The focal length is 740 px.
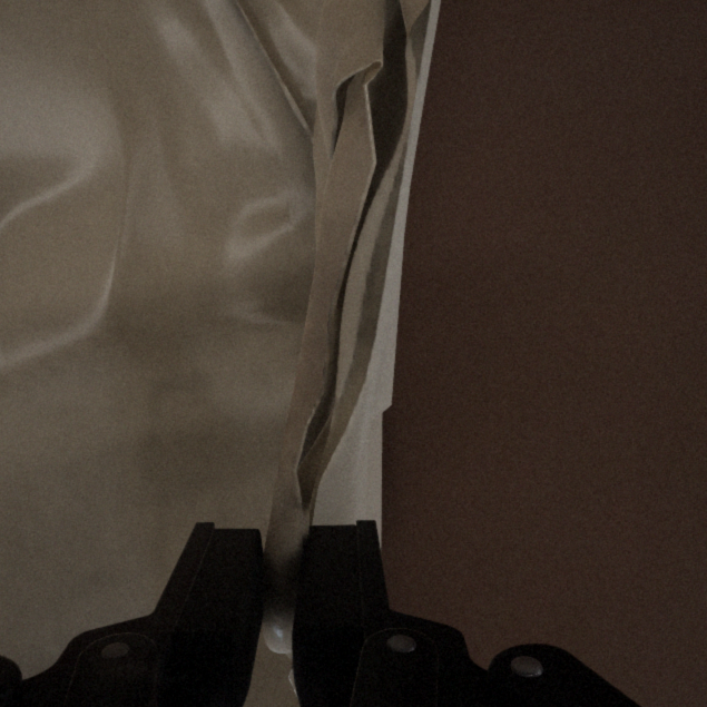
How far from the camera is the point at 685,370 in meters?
0.488

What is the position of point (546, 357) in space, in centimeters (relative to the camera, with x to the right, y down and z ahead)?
(11.7, 0.3, 45.2)

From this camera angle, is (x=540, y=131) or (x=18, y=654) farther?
(x=540, y=131)

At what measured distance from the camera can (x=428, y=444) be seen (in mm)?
439

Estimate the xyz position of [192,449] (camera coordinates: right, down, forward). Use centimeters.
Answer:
(-8.3, 4.9, 38.3)

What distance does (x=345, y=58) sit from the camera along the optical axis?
0.163 metres

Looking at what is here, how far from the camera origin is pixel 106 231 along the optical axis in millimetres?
343

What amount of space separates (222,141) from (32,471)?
182 millimetres

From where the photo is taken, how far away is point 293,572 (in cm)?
15.7

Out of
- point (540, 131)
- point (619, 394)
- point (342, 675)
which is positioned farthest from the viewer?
point (619, 394)

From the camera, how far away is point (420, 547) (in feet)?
1.483

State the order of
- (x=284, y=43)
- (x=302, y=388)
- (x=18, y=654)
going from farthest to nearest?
(x=18, y=654) → (x=284, y=43) → (x=302, y=388)

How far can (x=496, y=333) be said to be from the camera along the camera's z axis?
0.438 meters

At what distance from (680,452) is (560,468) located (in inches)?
3.67

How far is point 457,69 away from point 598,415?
22.9 centimetres

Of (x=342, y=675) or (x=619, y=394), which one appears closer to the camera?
(x=342, y=675)

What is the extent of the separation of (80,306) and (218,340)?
0.223 ft

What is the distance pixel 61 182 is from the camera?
339mm

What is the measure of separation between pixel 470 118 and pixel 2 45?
9.11 inches

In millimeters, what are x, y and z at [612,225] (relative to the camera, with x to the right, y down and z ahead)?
(156, -77, 448)

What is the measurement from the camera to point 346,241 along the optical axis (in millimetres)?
163

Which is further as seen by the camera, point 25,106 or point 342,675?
point 25,106

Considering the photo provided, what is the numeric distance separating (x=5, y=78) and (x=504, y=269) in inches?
10.71
